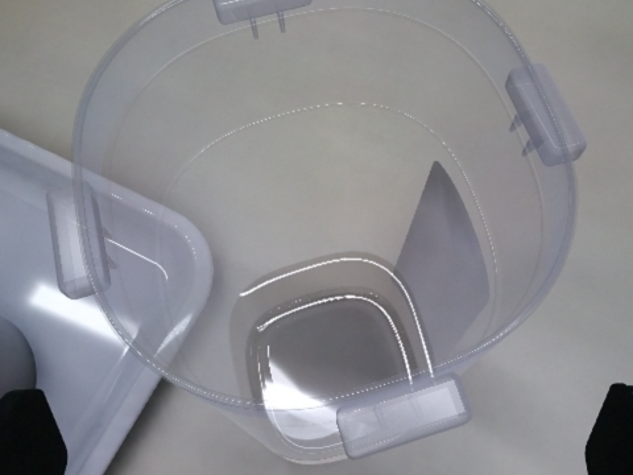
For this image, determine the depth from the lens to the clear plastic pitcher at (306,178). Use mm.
181 mm
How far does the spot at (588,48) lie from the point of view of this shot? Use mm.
313 mm
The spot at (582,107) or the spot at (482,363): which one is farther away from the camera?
The spot at (582,107)
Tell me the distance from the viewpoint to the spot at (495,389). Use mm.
248 mm
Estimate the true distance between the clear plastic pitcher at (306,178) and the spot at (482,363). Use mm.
119 mm
